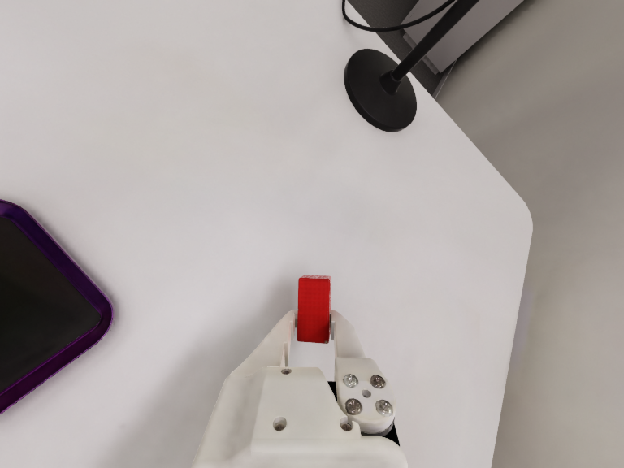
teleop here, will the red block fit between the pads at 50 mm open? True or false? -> true
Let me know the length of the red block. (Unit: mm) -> 42 mm
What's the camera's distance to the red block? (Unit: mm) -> 157 mm
